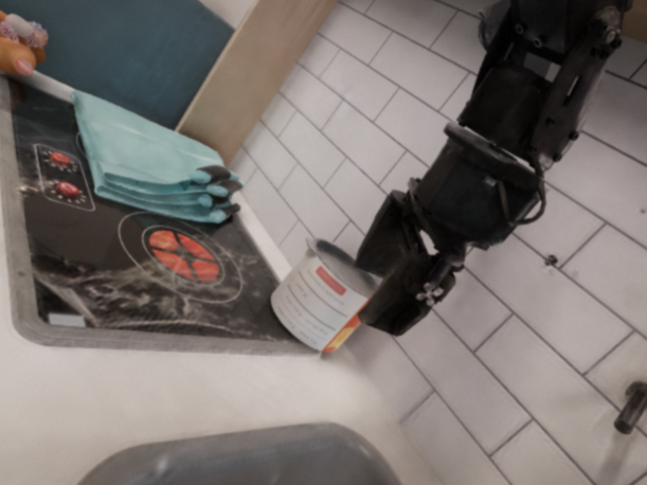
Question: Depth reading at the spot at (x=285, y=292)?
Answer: The distance between the lens and the spot at (x=285, y=292) is 306 mm.

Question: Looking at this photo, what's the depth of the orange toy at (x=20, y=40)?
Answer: In camera coordinates, the orange toy at (x=20, y=40) has a depth of 340 mm.

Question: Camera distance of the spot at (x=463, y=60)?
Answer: The estimated depth of the spot at (x=463, y=60) from the camera is 342 mm.

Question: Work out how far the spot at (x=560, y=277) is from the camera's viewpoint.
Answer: The range from the camera to the spot at (x=560, y=277) is 265 mm.

